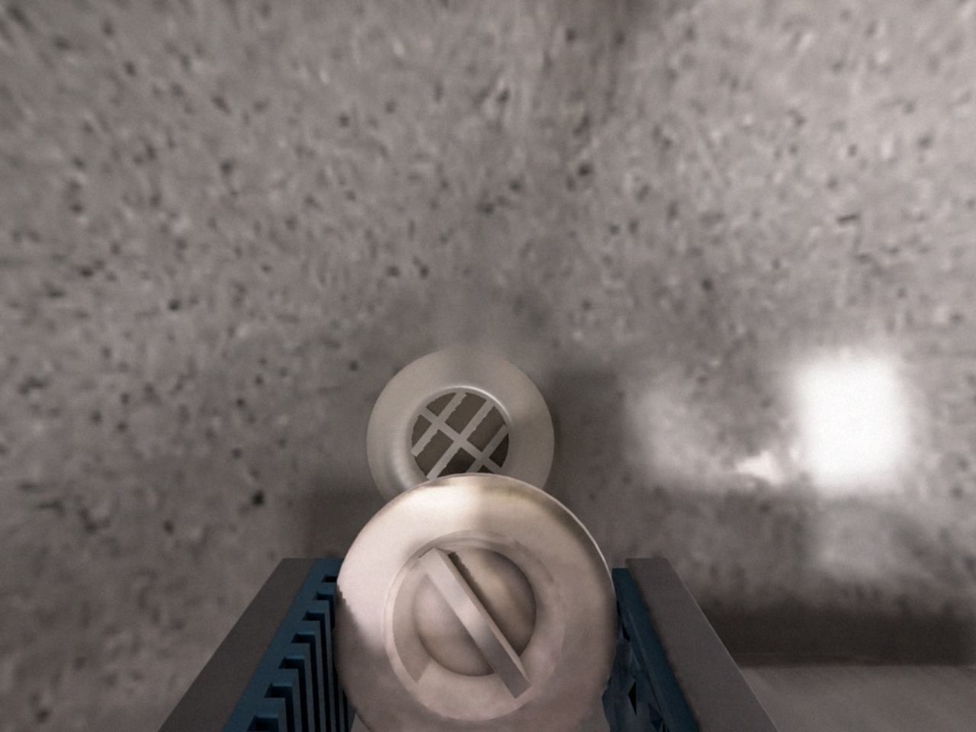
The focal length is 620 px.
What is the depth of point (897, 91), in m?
0.16
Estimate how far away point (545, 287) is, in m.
0.19
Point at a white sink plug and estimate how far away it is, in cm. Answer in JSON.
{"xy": [434, 611], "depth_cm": 8.1}
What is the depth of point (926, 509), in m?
0.17
